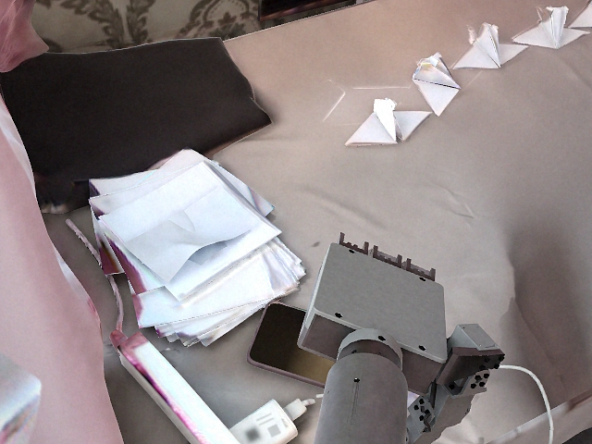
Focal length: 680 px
- camera-to-white power strip at (166,393) distance: 647 mm.
- the paper bird at (552,27) depth value: 1060 mm.
- the spot at (81,126) depth value: 875 mm.
- the white paper sheet at (216,223) depth value: 783 mm.
- distance between the white power strip at (166,393) and the white paper sheet at (216,223): 214 mm.
- distance between the spot at (577,49) and the paper bird at (552,27): 52 mm.
- depth order the spot at (577,49) vs the spot at (240,154) - farther: The spot at (577,49).
